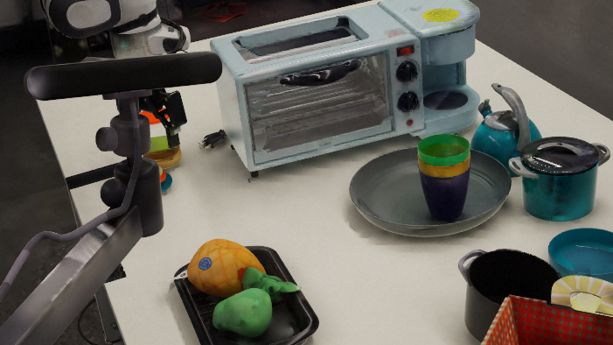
The plush pineapple located at [241, 272] is it farther from camera than the light blue toaster oven located at [389, 77]? no
Between the surface at [464, 269] and the surface at [361, 171], which is nearer the lens? surface at [464, 269]
Give the depth of the power cord located at [207, 140] relative to the camera. Answer in feet. Leave out the unit. 5.9
am i right that the surface at [378, 43] is further from camera than the surface at [395, 328] yes
How far is the surface at [498, 270] from where the picture was taken in feet? Leave out the unit. 4.2
